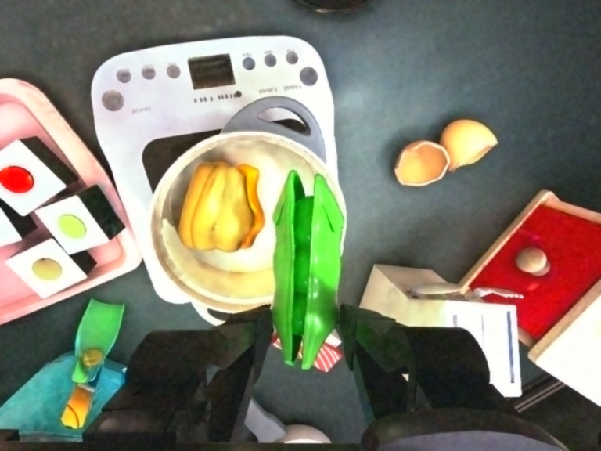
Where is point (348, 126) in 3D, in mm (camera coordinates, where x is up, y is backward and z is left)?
(83, -264, -40)

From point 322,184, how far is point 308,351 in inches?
2.97

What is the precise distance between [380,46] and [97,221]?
0.246 meters

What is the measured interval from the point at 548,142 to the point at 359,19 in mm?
232

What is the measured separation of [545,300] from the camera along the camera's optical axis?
284mm

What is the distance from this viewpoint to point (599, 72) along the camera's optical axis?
0.986 feet

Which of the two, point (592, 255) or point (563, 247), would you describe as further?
point (563, 247)

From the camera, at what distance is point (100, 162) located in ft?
0.759

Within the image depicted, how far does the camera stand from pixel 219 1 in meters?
0.212

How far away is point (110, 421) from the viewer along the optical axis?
2.58 inches

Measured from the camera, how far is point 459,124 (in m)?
0.262

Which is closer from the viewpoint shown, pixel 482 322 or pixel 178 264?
pixel 178 264

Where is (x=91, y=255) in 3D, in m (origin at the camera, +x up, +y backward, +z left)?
(-0.024, -0.252, 0.168)

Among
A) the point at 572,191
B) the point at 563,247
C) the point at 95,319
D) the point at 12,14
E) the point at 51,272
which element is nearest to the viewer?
the point at 12,14

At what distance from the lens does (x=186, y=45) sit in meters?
0.199

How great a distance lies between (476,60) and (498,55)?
0.073 ft

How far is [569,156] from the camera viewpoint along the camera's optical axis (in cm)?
33.0
